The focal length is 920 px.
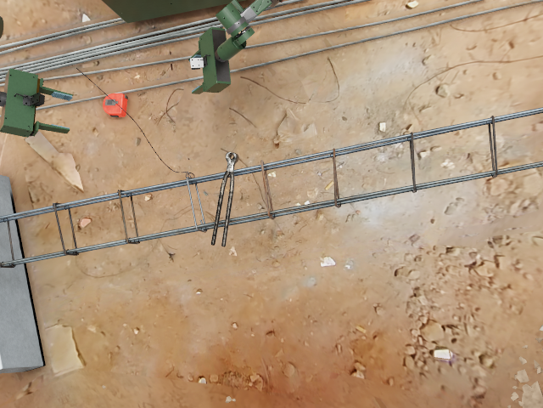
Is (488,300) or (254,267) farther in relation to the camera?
(254,267)

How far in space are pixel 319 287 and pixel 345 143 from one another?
41.5 cm

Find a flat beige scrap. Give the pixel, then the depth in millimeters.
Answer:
[64, 169], 2823 millimeters

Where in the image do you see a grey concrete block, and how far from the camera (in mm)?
[9, 298], 2680 mm

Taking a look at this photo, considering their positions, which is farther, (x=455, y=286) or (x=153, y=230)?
(x=153, y=230)

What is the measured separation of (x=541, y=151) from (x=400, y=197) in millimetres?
395

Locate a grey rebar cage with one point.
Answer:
(516, 168)

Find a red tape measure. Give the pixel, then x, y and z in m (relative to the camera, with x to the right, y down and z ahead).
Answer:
[121, 101], at (-0.451, -0.308, 2.777)

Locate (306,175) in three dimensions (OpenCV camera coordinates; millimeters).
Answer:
(100, -81, 2636)

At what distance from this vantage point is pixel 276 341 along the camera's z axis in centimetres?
257.7

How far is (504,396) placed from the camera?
2404 millimetres

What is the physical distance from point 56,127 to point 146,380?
2.663ft

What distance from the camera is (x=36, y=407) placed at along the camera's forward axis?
8.920ft

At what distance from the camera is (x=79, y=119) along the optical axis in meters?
2.85

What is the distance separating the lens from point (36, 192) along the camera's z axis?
2.85 metres

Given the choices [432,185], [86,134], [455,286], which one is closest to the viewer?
[432,185]

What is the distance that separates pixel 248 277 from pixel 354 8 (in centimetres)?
83.4

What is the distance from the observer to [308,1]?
2723 millimetres

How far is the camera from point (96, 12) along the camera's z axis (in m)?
2.89

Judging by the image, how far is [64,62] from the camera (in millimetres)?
2881

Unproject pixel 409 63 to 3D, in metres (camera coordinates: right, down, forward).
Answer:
(0.389, -0.397, 2.615)
